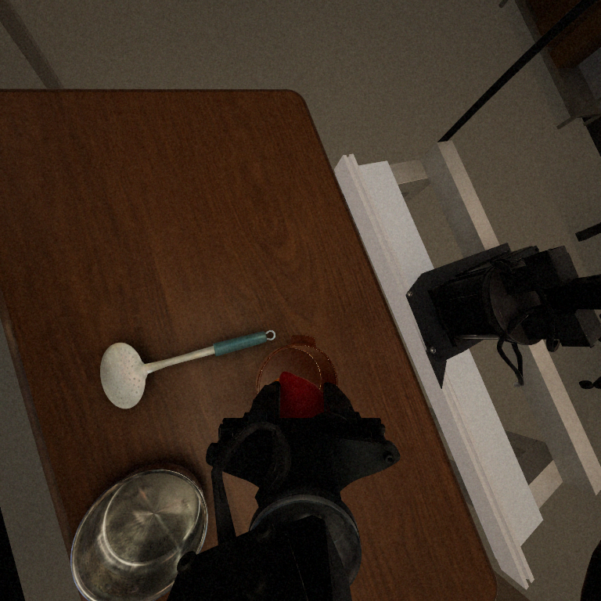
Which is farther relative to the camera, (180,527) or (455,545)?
(455,545)

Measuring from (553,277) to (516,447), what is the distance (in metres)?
0.433

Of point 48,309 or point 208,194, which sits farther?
point 208,194

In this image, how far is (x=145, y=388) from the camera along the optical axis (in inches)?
9.32

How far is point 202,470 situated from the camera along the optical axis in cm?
23.8

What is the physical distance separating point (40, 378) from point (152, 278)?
0.418 feet

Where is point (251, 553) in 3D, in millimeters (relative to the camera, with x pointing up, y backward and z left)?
(-68, -65, 13)

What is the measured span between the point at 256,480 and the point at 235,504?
0.166 metres

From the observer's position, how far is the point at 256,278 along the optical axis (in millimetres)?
289

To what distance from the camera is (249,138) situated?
0.320 meters

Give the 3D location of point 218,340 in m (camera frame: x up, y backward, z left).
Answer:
(-0.044, -0.264, 0.090)

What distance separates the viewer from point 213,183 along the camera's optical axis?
294 mm

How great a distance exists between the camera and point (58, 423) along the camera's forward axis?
0.213 metres

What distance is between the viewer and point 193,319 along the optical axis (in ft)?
0.855

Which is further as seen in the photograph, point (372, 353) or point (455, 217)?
point (455, 217)

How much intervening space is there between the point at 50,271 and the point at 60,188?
88 millimetres

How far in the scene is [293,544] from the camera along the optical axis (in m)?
0.071
